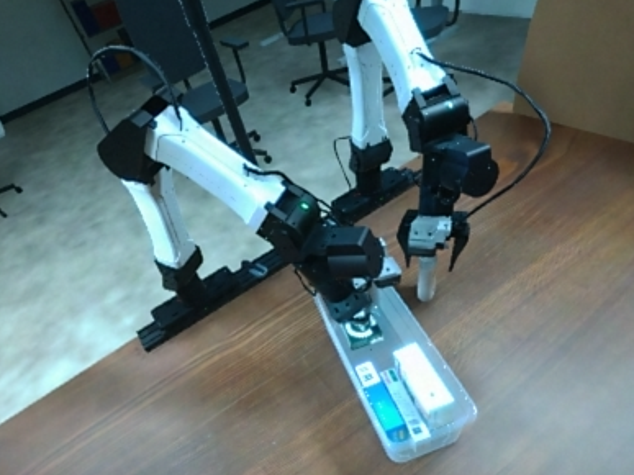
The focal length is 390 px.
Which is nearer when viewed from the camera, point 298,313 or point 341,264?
point 341,264

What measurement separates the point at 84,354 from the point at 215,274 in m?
1.376

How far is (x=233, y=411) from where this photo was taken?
645 millimetres

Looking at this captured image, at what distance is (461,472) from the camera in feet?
1.725

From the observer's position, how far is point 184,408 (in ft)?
2.178

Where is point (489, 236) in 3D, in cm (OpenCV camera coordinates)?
(36.0, 1.0, 87.4)

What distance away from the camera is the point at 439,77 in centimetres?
63.0

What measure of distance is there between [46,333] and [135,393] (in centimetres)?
164.3

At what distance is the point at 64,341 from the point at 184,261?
163.9cm

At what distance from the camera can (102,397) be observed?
2.327 ft

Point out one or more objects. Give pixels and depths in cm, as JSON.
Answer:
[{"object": "small dark green box", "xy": [354, 333], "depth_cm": 70.2}]

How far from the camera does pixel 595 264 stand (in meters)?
0.773

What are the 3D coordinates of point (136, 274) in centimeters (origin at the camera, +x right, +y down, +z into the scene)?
(-105.6, 22.8, 214.8)

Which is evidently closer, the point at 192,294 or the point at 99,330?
the point at 192,294

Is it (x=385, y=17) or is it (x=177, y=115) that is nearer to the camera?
(x=177, y=115)

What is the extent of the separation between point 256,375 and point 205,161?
0.410 meters

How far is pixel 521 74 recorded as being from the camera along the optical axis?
3.833 ft

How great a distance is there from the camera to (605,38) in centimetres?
99.0
